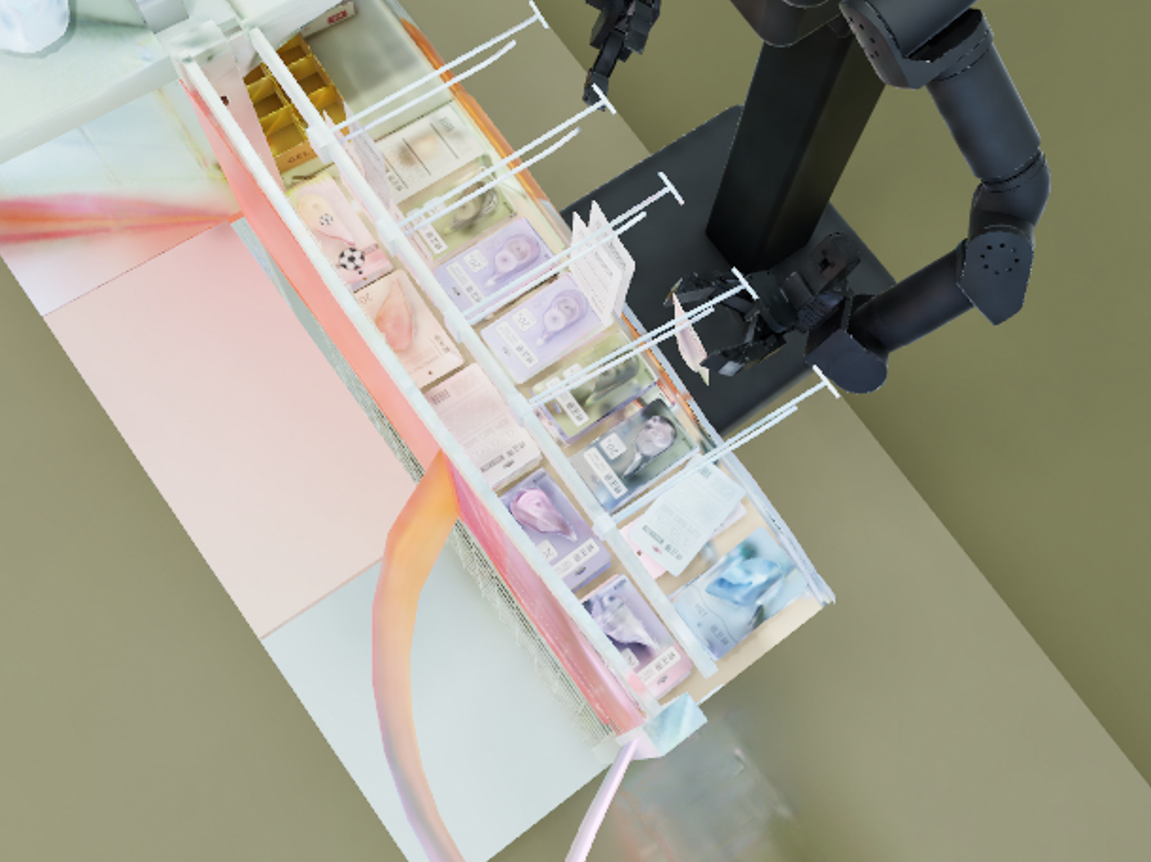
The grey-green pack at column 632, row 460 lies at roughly 5 feet from the camera.
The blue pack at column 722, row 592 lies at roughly 5 feet from the camera.
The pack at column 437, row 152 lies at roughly 6 feet from the camera.
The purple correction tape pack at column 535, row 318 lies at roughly 5 feet from the camera.
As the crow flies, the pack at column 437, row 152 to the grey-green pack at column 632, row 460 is 2 feet.
